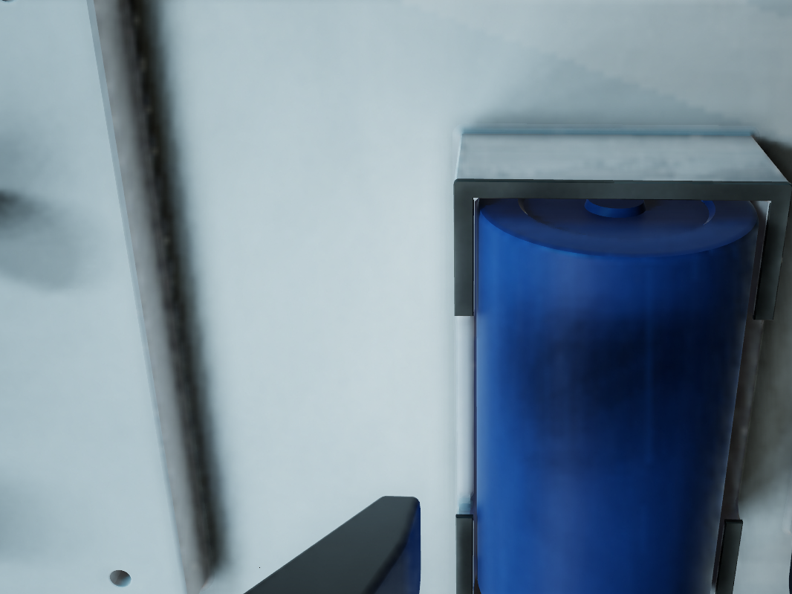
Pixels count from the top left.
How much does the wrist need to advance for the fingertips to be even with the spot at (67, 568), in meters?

0.039 m

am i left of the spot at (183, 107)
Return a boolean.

False

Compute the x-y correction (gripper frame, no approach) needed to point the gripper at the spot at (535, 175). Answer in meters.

Left: 0.008 m, then up: 0.037 m

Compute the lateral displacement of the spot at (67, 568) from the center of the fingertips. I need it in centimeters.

Left: 8.0 cm

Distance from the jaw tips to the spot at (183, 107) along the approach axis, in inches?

1.5 in

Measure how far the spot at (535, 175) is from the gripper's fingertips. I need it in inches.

1.7 in

